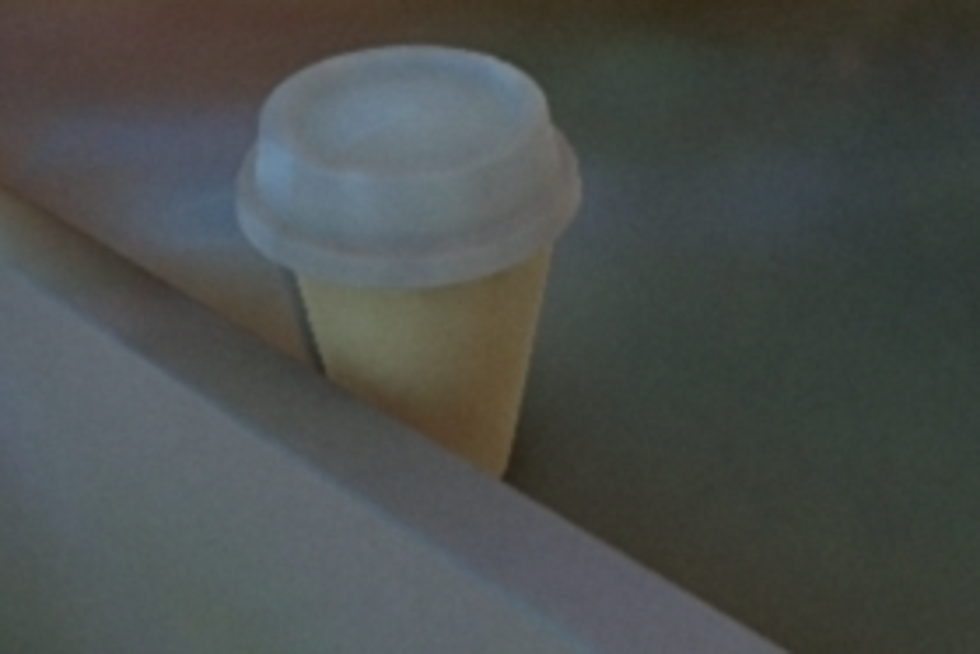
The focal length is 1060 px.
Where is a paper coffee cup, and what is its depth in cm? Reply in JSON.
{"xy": [393, 183], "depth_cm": 25.5}
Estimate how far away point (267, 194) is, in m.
0.277
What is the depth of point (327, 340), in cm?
29.4
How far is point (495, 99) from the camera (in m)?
0.295
